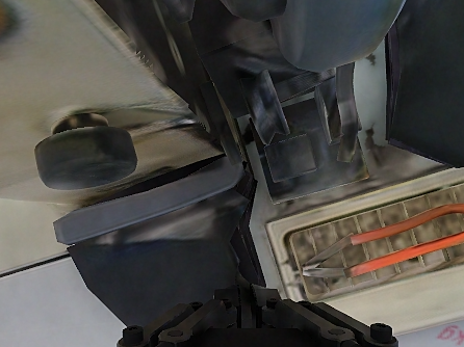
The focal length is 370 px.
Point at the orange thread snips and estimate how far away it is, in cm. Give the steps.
Pixel: (354, 239)
Edges: (388, 225), (399, 261)
Size in pixels = √((399 − 388)² + (261 − 225)²) = 38 px
True size ≈ 2.4 cm
Depth = focal length × true size ÷ size in pixels = 370 × 2.4 ÷ 38 = 23.4 cm
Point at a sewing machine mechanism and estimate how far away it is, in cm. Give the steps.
Pixel: (326, 137)
Edges: (255, 141), (357, 112)
Size in pixels = √((357 − 255)² + (141 − 112)²) = 106 px
True size ≈ 6.9 cm
Depth = focal length × true size ÷ size in pixels = 370 × 6.9 ÷ 106 = 24.1 cm
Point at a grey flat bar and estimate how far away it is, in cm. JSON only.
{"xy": [82, 218], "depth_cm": 22.8}
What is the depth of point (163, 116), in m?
0.157
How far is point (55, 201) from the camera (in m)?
0.251
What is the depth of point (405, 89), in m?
0.224
